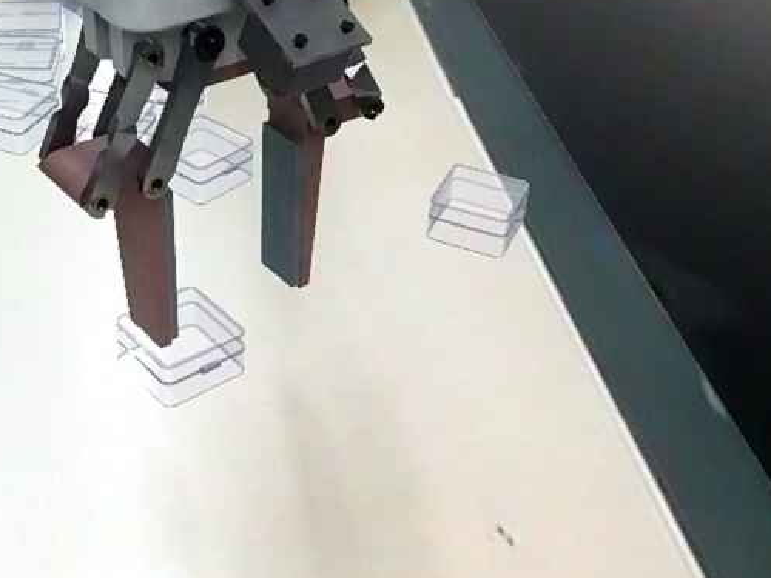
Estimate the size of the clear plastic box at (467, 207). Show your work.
Real size ≈ 4.2 cm
Endpoints: (431, 197), (522, 223)
Apparent size = √((522 - 431)² + (223 - 197)²) = 95 px
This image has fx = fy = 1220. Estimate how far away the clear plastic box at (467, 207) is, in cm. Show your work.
Distance = focal length × real size / apparent size = 1220 × 4.2 / 95 = 53.9 cm
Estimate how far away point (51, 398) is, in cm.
45.2
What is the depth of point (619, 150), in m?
0.641
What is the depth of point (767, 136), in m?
0.662
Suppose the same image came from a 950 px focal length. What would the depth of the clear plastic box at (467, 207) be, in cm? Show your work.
Distance = focal length × real size / apparent size = 950 × 4.2 / 95 = 42.0 cm
